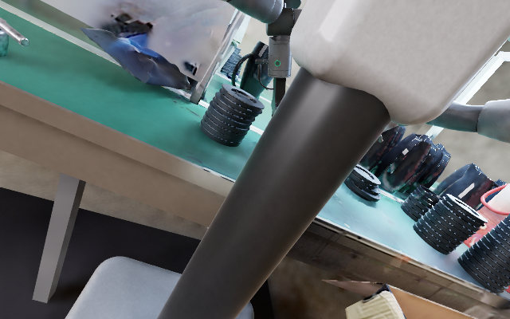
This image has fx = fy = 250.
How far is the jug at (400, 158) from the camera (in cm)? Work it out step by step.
Actual size ≈ 11.8 cm
Opposite edges: (391, 149), (415, 172)
Apparent size = √((415 − 391)² + (172 − 149)²) = 33 px
Depth = focal length × actual size ÷ apparent size = 250 × 11.8 ÷ 33 = 89.4 cm
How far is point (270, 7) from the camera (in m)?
0.49
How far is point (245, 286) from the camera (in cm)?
38.6
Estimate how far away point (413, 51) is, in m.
0.23
